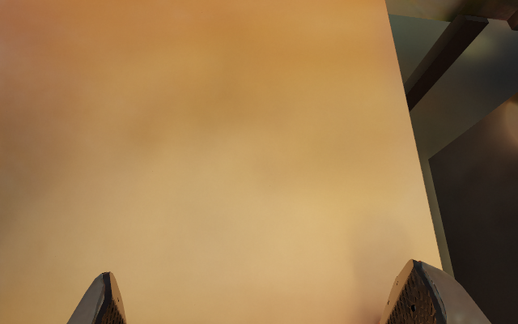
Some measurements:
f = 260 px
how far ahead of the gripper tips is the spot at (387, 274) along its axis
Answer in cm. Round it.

10 centimeters

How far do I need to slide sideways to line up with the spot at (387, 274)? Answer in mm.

right 145 millimeters

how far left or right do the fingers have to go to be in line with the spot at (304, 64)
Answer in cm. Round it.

right 8 centimeters

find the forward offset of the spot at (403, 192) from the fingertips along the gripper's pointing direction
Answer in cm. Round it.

19 centimeters

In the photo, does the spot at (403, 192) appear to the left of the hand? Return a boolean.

false

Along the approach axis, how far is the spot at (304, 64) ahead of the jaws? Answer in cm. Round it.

38 centimeters

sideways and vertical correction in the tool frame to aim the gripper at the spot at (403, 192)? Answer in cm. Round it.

right 19 centimeters and down 11 centimeters

